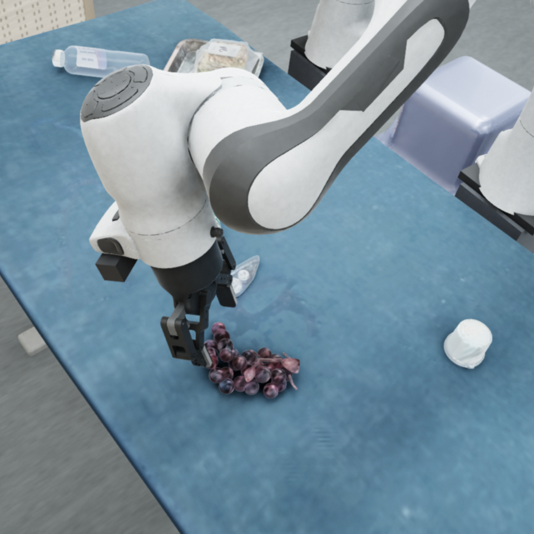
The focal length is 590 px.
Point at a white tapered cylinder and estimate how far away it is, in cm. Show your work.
Pixel: (472, 345)
Opposite edges: (457, 359), (482, 322)
Apparent span = √((482 - 457)² + (359 - 322)²) = 45 px
Real span ≈ 6.2 cm
Distance from the camera = focal length × real span / apparent span = 590 × 6.2 / 45 = 81.3 cm
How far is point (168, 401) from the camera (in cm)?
75.7
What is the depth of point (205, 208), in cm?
57.3
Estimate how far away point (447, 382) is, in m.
0.81
